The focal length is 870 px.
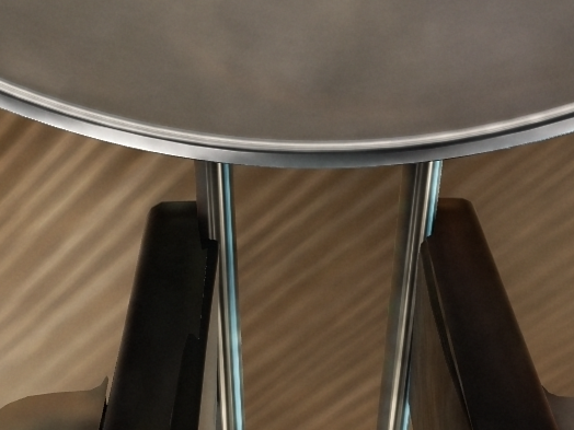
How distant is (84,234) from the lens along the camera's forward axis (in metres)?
0.163

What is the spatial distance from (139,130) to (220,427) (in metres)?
0.040

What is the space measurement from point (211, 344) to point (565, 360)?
123 mm

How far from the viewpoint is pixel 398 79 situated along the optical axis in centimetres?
8.0

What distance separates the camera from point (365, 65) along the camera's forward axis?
80 mm

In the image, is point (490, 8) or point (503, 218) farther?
point (503, 218)

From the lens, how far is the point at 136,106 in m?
0.078

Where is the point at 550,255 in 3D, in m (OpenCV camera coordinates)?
(0.051, 0.008, 0.169)

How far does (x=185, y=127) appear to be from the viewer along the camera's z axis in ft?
0.256

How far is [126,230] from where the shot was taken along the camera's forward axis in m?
0.163

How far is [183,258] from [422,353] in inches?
1.00

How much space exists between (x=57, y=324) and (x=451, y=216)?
10.9 cm

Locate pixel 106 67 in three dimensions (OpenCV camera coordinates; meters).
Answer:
(-0.016, -0.013, 0.078)

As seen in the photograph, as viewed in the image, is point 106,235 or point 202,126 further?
point 106,235

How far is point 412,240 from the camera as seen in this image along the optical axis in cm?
8.7

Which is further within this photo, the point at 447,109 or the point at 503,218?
the point at 503,218

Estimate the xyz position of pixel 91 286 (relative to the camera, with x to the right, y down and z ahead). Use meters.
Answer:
(-0.038, 0.014, 0.170)

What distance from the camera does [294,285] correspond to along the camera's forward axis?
171mm

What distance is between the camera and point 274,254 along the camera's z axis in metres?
0.167

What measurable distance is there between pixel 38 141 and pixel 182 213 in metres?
0.070
